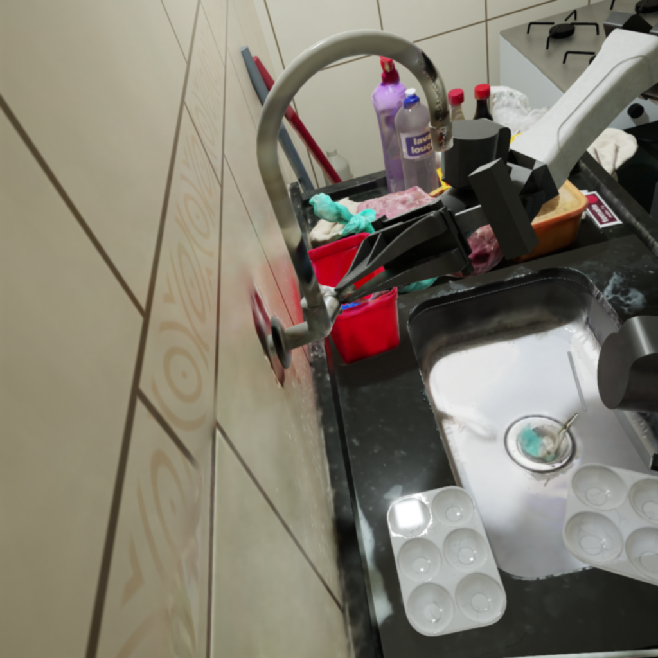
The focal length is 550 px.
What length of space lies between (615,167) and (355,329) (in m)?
0.67

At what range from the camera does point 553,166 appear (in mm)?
617

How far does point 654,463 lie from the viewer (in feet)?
1.52

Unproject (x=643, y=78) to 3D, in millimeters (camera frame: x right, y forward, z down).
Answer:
(354, 622, -282)

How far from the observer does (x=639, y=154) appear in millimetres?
1510

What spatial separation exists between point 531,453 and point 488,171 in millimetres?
505

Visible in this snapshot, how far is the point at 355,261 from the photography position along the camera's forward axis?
1.894ft

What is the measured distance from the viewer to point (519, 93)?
1.07m

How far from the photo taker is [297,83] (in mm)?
381

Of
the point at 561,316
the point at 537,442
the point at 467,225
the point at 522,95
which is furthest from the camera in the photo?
the point at 522,95

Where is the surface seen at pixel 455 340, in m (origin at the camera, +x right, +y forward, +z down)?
(0.226, 0.982, 0.020)

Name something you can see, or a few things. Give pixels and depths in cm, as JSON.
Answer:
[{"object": "sink drain strainer", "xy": [524, 436], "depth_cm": 86.3}, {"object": "silver wall tap", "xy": [316, 306], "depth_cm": 51.4}, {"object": "green knotted bag", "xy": [328, 206], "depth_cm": 88.0}, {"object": "steel sink", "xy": [428, 328], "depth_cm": 96.2}, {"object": "white egg tray", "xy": [441, 580], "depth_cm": 58.8}]

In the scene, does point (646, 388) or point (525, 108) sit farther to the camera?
point (525, 108)

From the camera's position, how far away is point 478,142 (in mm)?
550

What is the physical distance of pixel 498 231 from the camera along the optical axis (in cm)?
53.0

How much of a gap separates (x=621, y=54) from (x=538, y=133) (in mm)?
120

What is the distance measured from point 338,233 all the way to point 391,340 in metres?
0.28

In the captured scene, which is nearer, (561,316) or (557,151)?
(557,151)
